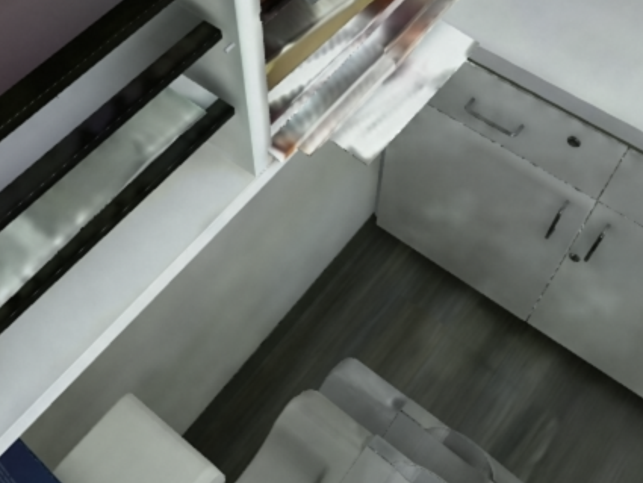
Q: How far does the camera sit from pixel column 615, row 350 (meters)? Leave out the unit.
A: 1.70
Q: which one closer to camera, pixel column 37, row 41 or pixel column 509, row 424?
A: pixel column 37, row 41
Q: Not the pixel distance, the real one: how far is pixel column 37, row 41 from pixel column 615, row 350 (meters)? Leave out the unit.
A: 1.63
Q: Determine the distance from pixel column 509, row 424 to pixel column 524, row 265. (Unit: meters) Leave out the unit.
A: 0.41
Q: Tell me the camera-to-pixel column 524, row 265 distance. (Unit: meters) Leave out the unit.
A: 1.68
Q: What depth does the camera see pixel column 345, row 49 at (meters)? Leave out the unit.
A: 0.52
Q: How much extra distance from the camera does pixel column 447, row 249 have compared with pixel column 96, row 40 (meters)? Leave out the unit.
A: 1.55
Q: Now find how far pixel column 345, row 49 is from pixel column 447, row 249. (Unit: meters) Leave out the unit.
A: 1.36
